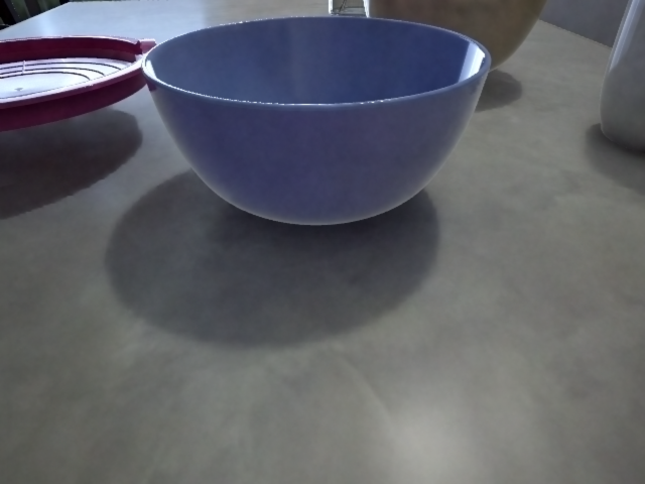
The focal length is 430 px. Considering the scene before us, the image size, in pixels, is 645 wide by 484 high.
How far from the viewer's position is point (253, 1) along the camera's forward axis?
765mm

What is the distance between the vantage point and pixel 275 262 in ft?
0.614

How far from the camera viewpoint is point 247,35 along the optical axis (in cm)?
24.3

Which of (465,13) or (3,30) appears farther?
(3,30)

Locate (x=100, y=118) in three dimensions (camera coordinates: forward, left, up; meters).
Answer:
(0.325, 0.169, 0.094)

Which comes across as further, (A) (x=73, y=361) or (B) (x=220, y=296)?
(B) (x=220, y=296)

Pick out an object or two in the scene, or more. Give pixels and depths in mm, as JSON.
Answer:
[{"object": "blue bowl", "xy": [271, 142], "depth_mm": 142}]

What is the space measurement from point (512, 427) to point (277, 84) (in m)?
0.219

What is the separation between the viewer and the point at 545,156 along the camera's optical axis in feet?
0.871

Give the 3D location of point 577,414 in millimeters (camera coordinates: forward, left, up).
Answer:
(129, -77, -52)

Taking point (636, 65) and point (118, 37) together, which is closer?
point (636, 65)

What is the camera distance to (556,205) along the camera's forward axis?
22.1 centimetres

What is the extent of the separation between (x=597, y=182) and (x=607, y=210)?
3.0cm

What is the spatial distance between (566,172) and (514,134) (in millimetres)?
56

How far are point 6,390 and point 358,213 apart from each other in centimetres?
13.6

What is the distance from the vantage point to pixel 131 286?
0.176 metres

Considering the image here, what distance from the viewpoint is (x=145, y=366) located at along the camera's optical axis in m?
0.145

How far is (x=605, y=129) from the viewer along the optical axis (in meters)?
0.285
